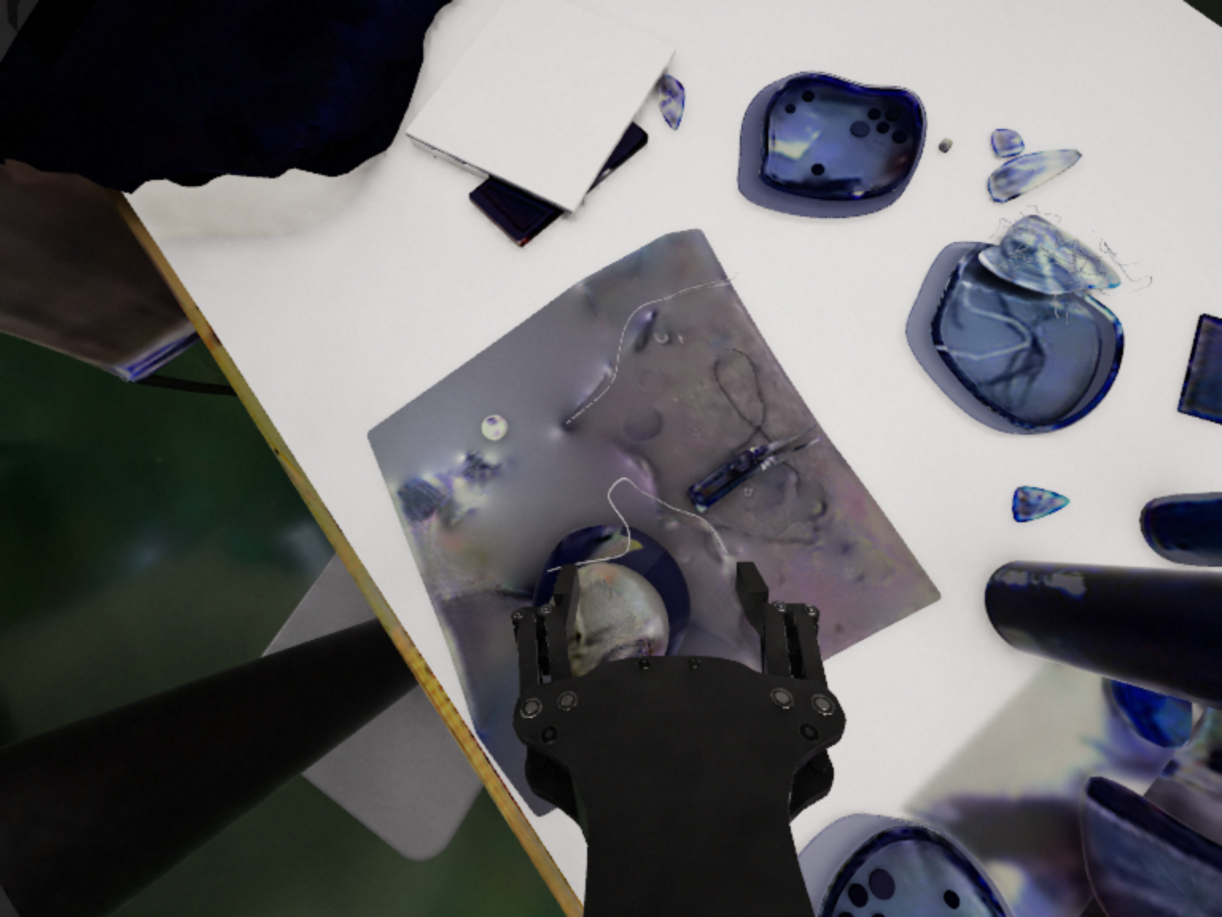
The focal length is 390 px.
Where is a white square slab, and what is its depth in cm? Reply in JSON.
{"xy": [552, 67], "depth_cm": 36.8}
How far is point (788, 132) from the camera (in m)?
0.364
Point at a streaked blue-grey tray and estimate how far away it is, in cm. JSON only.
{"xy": [1054, 368], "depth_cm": 31.5}
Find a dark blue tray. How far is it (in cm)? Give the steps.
Pixel: (790, 145)
Opposite edges: (740, 130), (917, 164)
Span in pixels = sqrt((917 - 740)**2 + (164 - 130)**2) = 180 px
Physical span ~ 16.1 cm
Depth = focal length * physical span / span in pixels = 390 * 16.1 / 180 = 34.9 cm
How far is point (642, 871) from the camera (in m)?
0.077
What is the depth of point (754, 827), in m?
0.082
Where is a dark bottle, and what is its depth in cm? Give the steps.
Pixel: (1066, 623)
Opposite edges: (1101, 676), (1107, 565)
Span in pixels = sqrt((1107 - 1101)**2 + (676 - 565)**2) = 111 px
Physical span ~ 6.4 cm
Depth = focal length * physical span / span in pixels = 390 * 6.4 / 111 = 22.5 cm
